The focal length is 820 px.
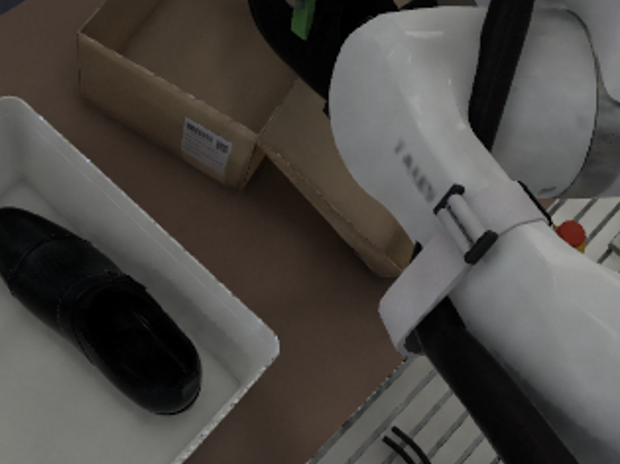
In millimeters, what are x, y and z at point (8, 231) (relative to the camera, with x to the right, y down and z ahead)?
(-287, -1, 771)

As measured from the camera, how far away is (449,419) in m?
0.977

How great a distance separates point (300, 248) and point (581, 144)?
522 millimetres

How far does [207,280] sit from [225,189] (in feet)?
0.682

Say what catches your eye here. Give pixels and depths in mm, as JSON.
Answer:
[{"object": "black shoe", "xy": [128, 333], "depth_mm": 772}]

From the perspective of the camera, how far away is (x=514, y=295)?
11.65 inches

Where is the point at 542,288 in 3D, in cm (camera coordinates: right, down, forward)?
(8.0, 1.9, 28.9)

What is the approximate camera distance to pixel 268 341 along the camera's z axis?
2.317 ft

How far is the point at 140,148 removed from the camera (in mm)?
896

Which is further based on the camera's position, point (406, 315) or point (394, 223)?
point (394, 223)

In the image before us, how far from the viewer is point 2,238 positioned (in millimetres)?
768

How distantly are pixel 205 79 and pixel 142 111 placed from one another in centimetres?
11.6

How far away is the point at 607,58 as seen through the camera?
14.97 inches

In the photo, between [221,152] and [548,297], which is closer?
[548,297]

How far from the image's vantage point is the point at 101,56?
81.0cm

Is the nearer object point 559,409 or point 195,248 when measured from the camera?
point 559,409

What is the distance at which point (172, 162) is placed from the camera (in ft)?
2.944

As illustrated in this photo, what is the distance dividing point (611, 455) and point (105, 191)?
55.4 cm
